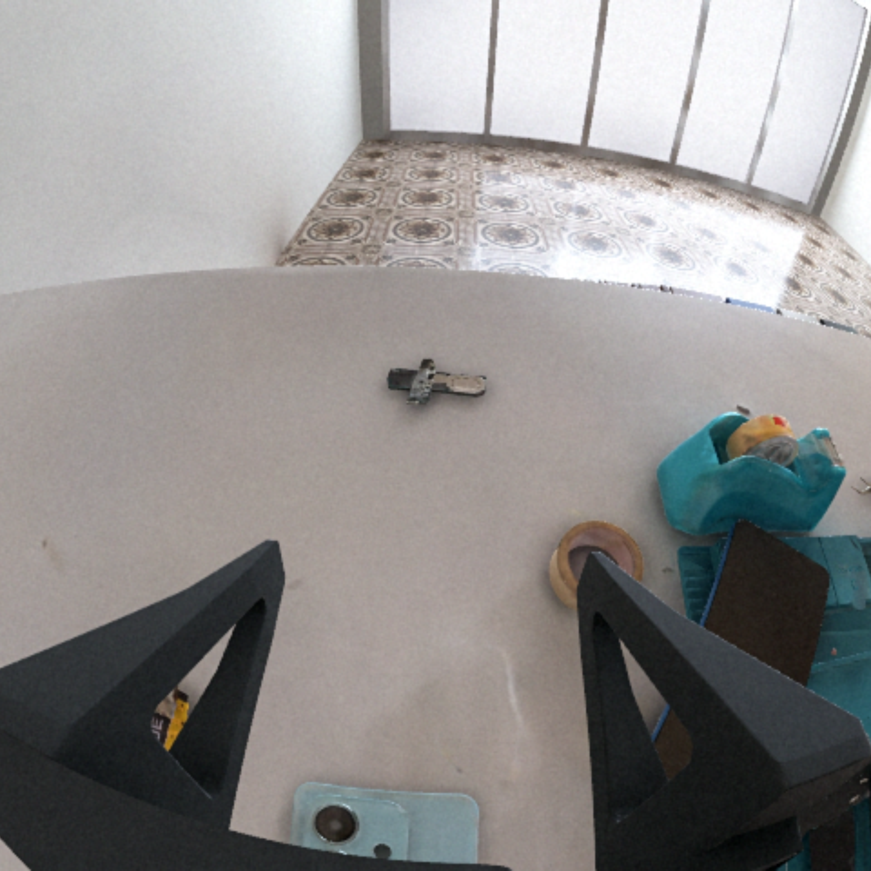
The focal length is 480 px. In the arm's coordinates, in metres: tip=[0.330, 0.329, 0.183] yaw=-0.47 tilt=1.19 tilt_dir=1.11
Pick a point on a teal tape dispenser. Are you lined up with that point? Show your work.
Teal tape dispenser: pixel (761, 494)
Spot straight below the gripper: (426, 666)
Error right in the image ≈ 0.180 m
Error up in the image ≈ 0.080 m
Image right, in the arm's axes = (cos(yaw), sin(yaw)) = (cos(-0.47), sin(-0.47)) = (0.892, -0.453)
Image up, in the arm's axes = (-sin(yaw), cos(yaw)) = (0.453, 0.892)
Move = error right × image right + error up × image up = 0.180 × (0.892, -0.453) + 0.080 × (0.453, 0.892) = (0.197, -0.010) m
New position = tip + move = (0.330, 0.329) + (0.197, -0.010) = (0.527, 0.319) m
Length of the move = √(0.197² + (-0.010)²) = 0.197 m
Lined up (within 0.02 m)? 0.197 ≥ 0.02, so no
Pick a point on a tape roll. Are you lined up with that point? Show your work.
Tape roll: pixel (779, 445)
Spot straight below the gripper: (426, 666)
Error right in the image ≈ 0.180 m
Error up in the image ≈ 0.094 m
Image right, in the arm's axes = (cos(yaw), sin(yaw)) = (cos(-0.47), sin(-0.47)) = (0.892, -0.453)
Image up, in the arm's axes = (-sin(yaw), cos(yaw)) = (0.453, 0.892)
Move = error right × image right + error up × image up = 0.180 × (0.892, -0.453) + 0.094 × (0.453, 0.892) = (0.203, 0.002) m
New position = tip + move = (0.330, 0.329) + (0.203, 0.002) = (0.533, 0.331) m
Length of the move = √(0.203² + 0.002²) = 0.203 m
Lined up (within 0.02 m)? 0.203 ≥ 0.02, so no
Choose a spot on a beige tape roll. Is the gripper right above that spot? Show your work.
Beige tape roll: pixel (616, 543)
Spot straight below the gripper: (426, 666)
Error right in the image ≈ 0.094 m
Error up in the image ≈ 0.064 m
Image right, in the arm's axes = (cos(yaw), sin(yaw)) = (cos(-0.47), sin(-0.47)) = (0.892, -0.453)
Image up, in the arm's axes = (-sin(yaw), cos(yaw)) = (0.453, 0.892)
Move = error right × image right + error up × image up = 0.094 × (0.892, -0.453) + 0.064 × (0.453, 0.892) = (0.113, 0.015) m
New position = tip + move = (0.330, 0.329) + (0.113, 0.015) = (0.443, 0.344) m
Length of the move = √(0.113² + 0.015²) = 0.114 m
Lined up (within 0.02 m)? 0.114 ≥ 0.02, so no
